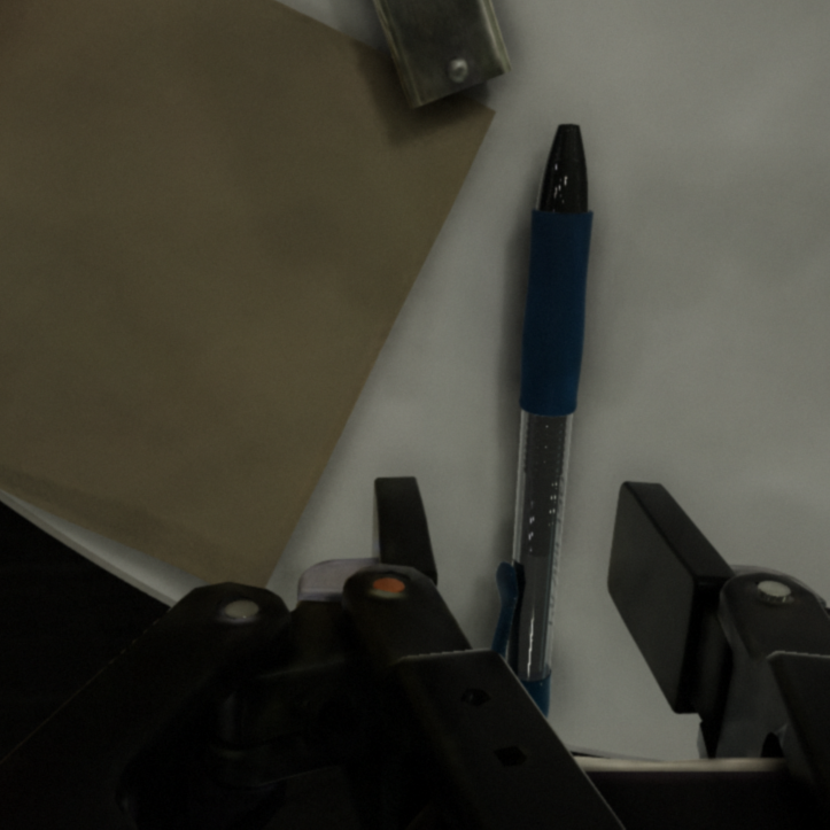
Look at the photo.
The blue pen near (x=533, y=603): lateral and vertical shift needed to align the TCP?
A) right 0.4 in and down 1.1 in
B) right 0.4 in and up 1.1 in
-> A
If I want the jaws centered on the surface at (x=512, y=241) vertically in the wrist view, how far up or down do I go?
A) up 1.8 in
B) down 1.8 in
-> A
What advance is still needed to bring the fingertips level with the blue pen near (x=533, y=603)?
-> 0.9 in
